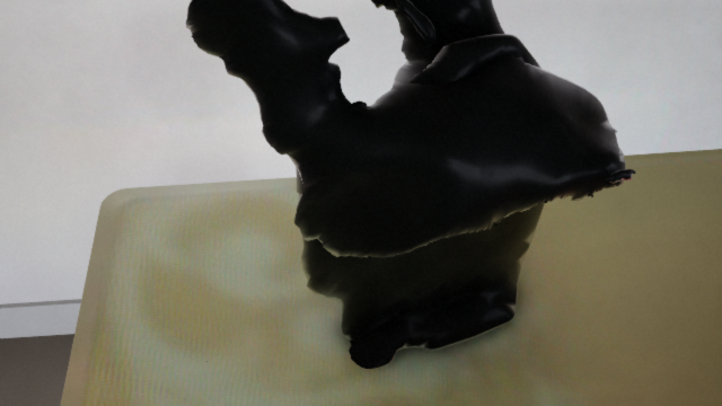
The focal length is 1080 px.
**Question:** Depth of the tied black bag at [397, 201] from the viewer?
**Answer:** Roughly 72.5 centimeters.

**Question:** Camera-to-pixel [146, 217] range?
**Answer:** Roughly 109.3 centimeters.

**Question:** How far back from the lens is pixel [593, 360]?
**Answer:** Roughly 92.8 centimeters.

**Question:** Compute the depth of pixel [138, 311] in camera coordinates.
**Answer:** Roughly 100.2 centimeters.

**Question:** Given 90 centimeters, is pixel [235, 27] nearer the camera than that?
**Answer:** Yes.

